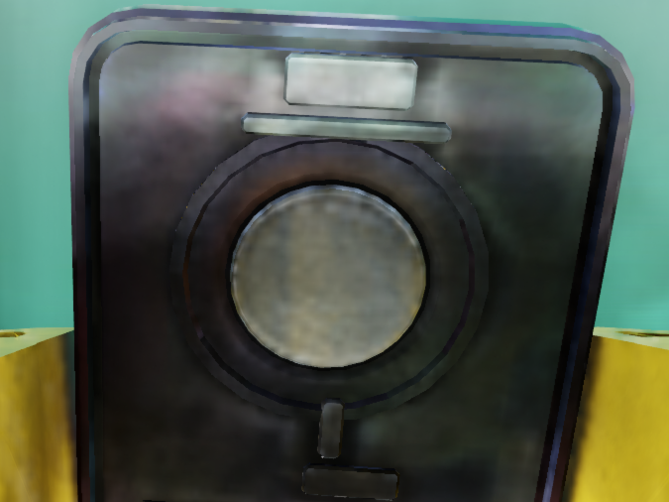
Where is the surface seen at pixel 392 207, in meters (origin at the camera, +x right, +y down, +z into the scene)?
(0.005, -0.004, 0.086)

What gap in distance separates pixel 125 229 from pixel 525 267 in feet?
0.113

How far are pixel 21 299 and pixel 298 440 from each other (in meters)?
0.075

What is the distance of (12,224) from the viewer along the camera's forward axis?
0.148 m

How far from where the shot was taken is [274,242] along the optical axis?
86 mm

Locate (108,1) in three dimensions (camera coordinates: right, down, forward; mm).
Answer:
(-31, -35, 138)

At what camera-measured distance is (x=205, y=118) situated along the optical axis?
83 millimetres

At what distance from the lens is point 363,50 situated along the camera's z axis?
8.2cm

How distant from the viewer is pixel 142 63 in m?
0.081

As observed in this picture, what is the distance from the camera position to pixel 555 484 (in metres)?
0.095

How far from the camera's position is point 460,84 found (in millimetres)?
83

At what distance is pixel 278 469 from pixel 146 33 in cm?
4.2

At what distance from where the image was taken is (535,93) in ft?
0.273

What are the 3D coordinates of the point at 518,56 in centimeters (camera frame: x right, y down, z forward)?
(1.5, -1.6, 8.3)

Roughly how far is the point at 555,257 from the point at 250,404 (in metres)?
0.030

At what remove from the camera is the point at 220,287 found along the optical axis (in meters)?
0.088
